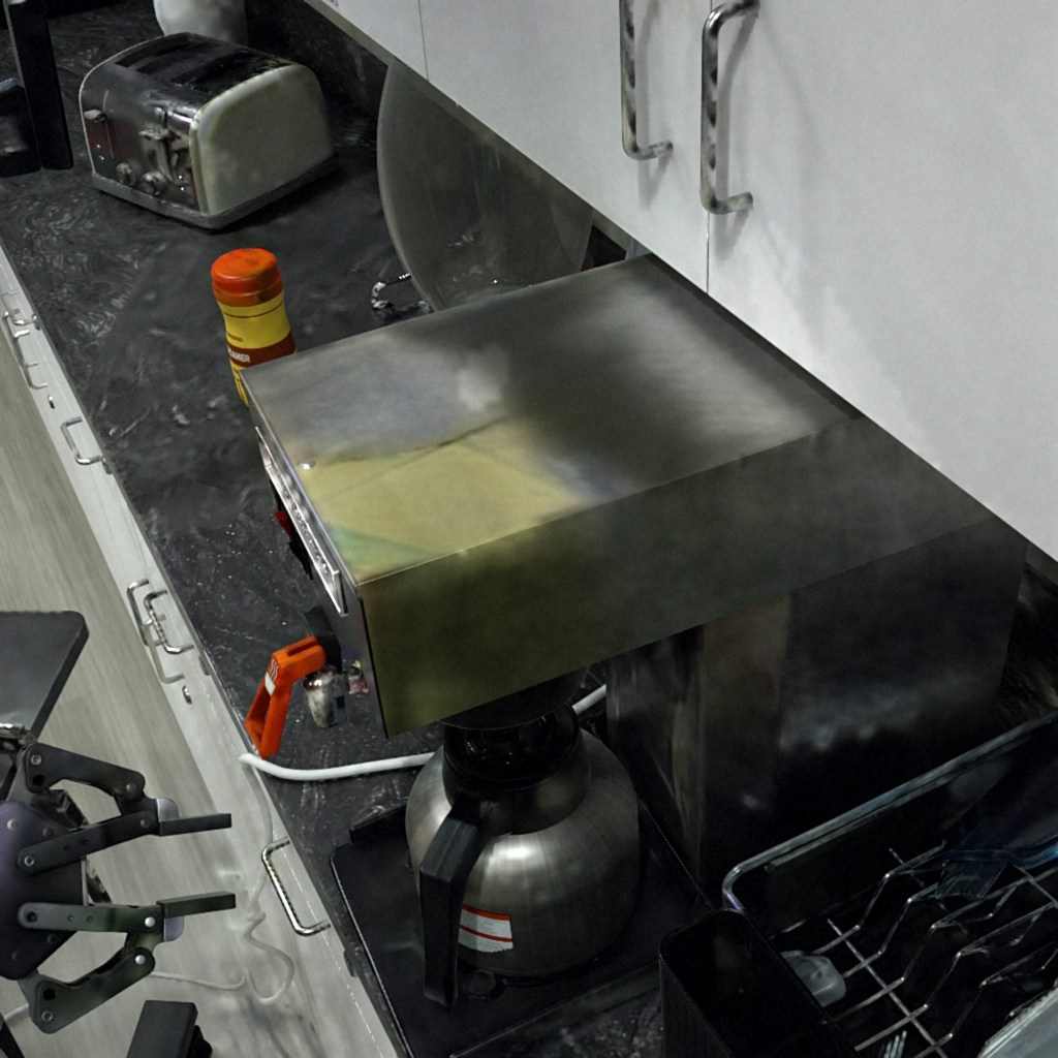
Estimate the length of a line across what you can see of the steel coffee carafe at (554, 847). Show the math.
Physical size ~ 15.6 cm
Opposite edges: (412, 863), (639, 838)
Size in the image = sqrt((639 - 412)**2 + (863 - 838)**2) = 228 px
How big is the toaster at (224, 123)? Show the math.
Physical size ~ 34.8 cm
Opposite edges: (91, 159), (323, 97)
Size in the image = sqrt((323 - 91)**2 + (159 - 97)**2) = 240 px
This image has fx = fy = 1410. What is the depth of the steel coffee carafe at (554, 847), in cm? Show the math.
Distance from the camera = focal length * physical size / size in the image = 1410 * 15.6 / 228 = 96.5 cm
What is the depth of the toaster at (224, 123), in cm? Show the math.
Distance from the camera = focal length * physical size / size in the image = 1410 * 34.8 / 240 = 204.4 cm
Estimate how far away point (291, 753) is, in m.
1.179
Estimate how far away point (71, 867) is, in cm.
68.2
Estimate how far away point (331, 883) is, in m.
1.073
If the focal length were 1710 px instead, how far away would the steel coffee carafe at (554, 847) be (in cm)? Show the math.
Distance from the camera = focal length * physical size / size in the image = 1710 * 15.6 / 228 = 117.0 cm
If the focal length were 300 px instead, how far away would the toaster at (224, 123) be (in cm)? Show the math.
Distance from the camera = focal length * physical size / size in the image = 300 * 34.8 / 240 = 43.5 cm
